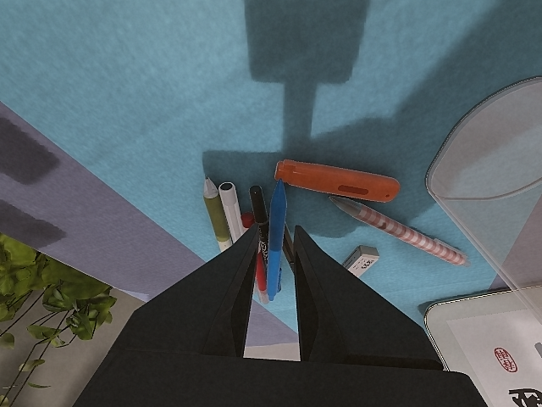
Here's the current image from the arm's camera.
Report the depth value at the orange rounded case seen at <371, 182>. Answer: 10.9 cm.
how far away is pixel <152, 282> from the pink checkered pen seen at <434, 249> Answer: 29.1 cm.
Estimate the extra distance from the camera to pixel <152, 282> compared with the blue pen seen at <279, 220>. Answer: 11.5 cm.
